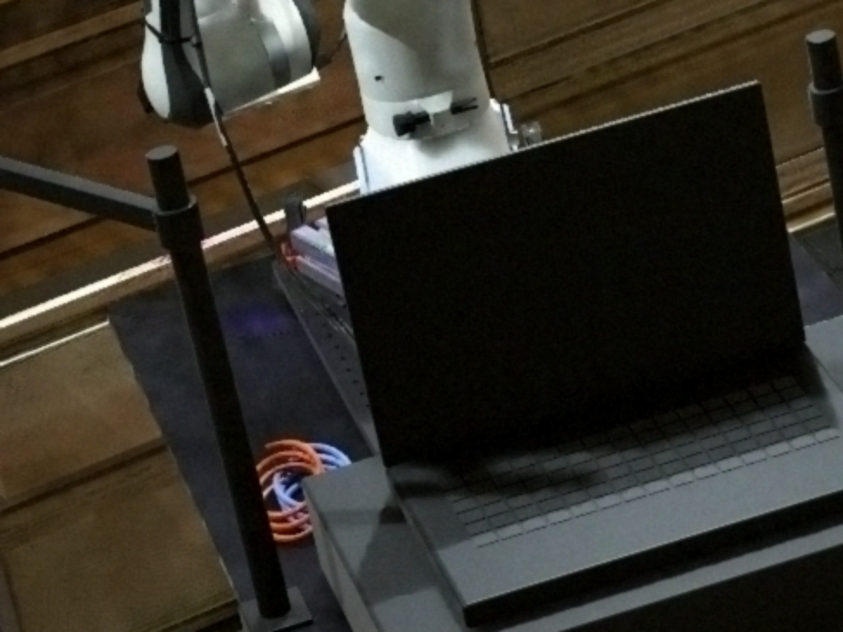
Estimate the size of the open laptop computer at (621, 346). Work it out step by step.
Physical size ≈ 35.9 cm
Edges: (374, 424), (797, 292)
Size in pixels = √((797 − 374)² + (424 − 292)²) = 443 px
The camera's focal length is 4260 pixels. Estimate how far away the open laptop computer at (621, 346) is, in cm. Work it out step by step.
Depth = focal length × physical size ÷ size in pixels = 4260 × 35.9 ÷ 443 = 345.2 cm
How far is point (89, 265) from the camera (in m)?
5.125
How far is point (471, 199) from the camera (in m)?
3.321
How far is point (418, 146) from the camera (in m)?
3.768
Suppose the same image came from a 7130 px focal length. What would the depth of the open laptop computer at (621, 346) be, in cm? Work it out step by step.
Depth = focal length × physical size ÷ size in pixels = 7130 × 35.9 ÷ 443 = 577.8 cm
